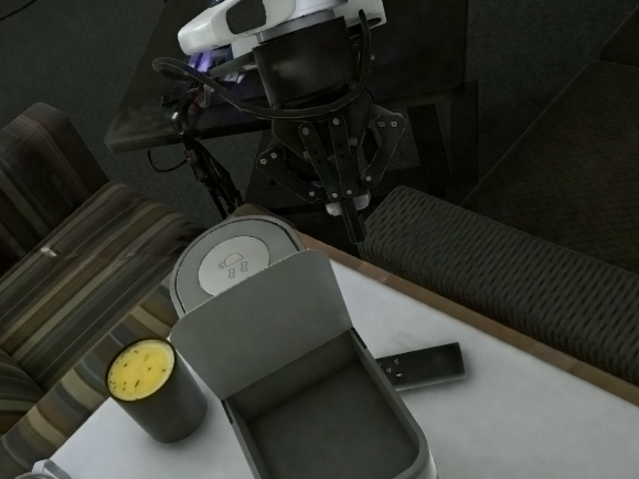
* **3D distance between the black remote control at (x=415, y=365) and the candle jar at (x=128, y=375):** 318 mm.
* **range the spot at pixel (x=223, y=267) to the spot at pixel (x=526, y=406):** 371 mm.
* **camera-nearest of the spot at pixel (x=13, y=411) and the black remote control at (x=415, y=365):** The black remote control at (x=415, y=365).
* **the spot at pixel (x=526, y=406) distance from lens:** 794 mm.
* **viewer distance to the candle jar at (x=128, y=375):** 841 mm.
* **Euclidean the spot at pixel (x=567, y=457)–the spot at pixel (x=13, y=411):** 800 mm.
* **estimated depth of the spot at pixel (x=256, y=310):** 471 mm.
* **the spot at pixel (x=223, y=267) distance to camera:** 608 mm.
